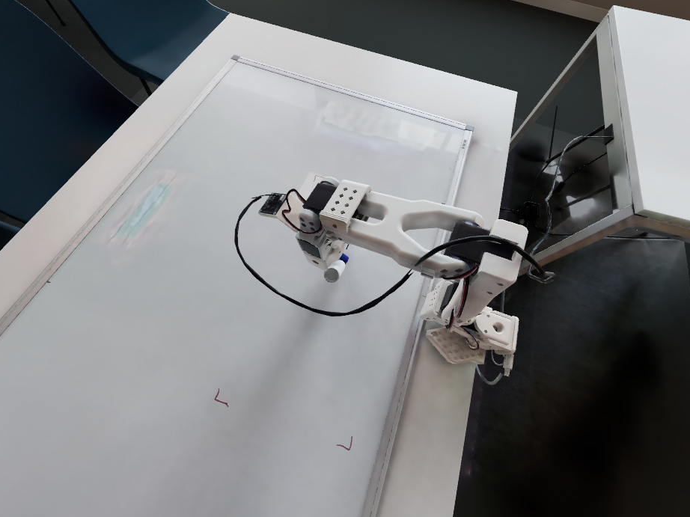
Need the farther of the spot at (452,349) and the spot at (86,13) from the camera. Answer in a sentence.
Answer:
Depth comparison of the spot at (452,349) and the spot at (86,13): the farther is the spot at (86,13).
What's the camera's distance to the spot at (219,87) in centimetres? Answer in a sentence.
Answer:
The camera sees the spot at (219,87) at a depth of 58.2 centimetres.
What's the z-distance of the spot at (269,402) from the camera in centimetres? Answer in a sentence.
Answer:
The picture puts the spot at (269,402) at a depth of 36.8 centimetres.
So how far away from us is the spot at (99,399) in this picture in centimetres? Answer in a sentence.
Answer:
Along the camera's viewing axis, the spot at (99,399) is 37.1 centimetres out.
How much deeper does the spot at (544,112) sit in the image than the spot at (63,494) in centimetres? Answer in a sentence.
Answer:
The extra depth of the spot at (544,112) over the spot at (63,494) is 125.2 centimetres.
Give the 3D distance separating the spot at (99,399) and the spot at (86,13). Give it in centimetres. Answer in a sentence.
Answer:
The distance of the spot at (99,399) from the spot at (86,13) is about 130.4 centimetres.
